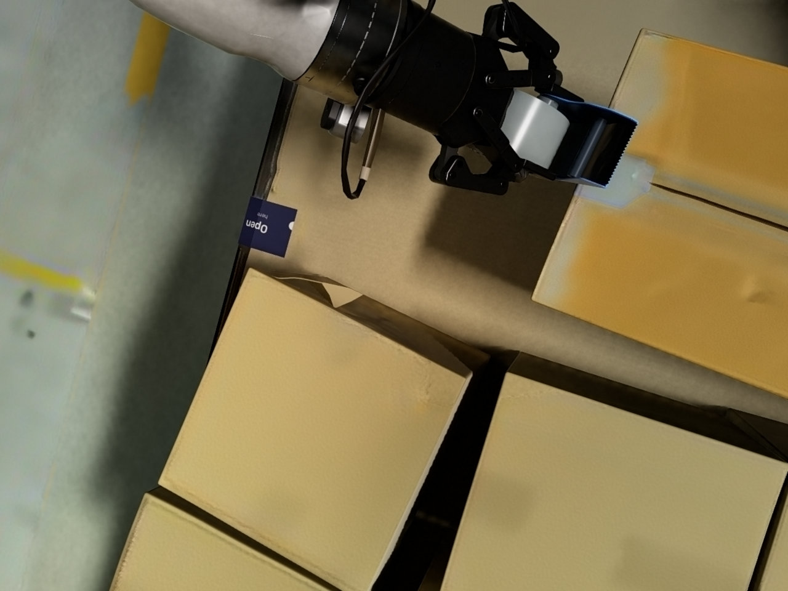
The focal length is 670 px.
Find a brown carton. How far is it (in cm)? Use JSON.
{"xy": [327, 454], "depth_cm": 68.8}
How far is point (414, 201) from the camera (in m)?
0.917
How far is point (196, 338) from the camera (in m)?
2.015
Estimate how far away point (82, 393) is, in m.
2.110
